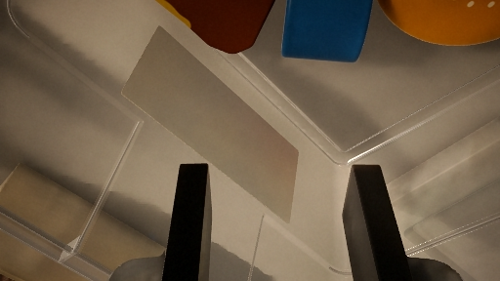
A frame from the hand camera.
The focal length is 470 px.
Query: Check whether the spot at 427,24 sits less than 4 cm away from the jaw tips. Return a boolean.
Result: False
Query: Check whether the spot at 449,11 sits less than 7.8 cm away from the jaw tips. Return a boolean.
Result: False
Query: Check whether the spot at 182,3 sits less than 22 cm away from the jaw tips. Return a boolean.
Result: True
